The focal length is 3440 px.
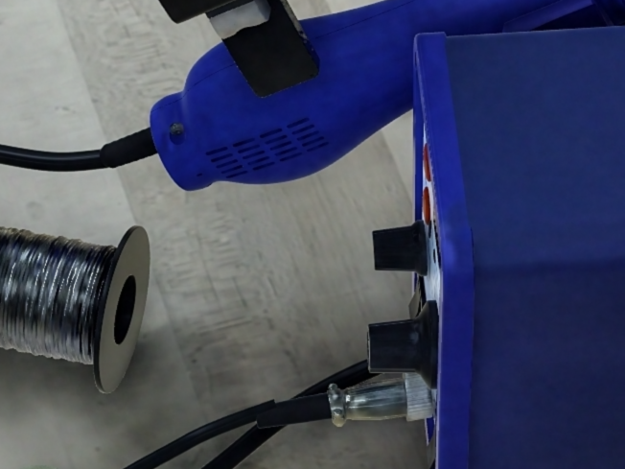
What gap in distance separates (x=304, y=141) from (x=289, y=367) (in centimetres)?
8.0

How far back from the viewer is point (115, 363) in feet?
3.655

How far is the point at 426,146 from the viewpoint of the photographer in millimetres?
1044

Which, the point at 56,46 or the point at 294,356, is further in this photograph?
the point at 56,46

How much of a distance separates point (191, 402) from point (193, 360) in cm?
1.8

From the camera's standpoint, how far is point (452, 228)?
0.983 metres

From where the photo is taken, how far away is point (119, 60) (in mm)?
1225

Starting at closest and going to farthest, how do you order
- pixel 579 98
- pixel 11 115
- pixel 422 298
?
pixel 579 98 → pixel 422 298 → pixel 11 115

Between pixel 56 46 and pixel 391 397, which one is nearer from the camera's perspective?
pixel 391 397

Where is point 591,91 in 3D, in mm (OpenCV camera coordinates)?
(83, -42, 1018)

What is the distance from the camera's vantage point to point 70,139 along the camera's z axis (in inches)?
47.25

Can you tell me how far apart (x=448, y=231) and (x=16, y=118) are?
0.269 metres

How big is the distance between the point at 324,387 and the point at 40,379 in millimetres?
98

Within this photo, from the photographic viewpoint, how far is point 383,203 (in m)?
1.178

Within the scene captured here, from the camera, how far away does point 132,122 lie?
47.44 inches

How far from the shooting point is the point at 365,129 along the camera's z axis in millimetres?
1102

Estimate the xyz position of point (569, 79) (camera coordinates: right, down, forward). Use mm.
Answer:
(76, -46, 1022)
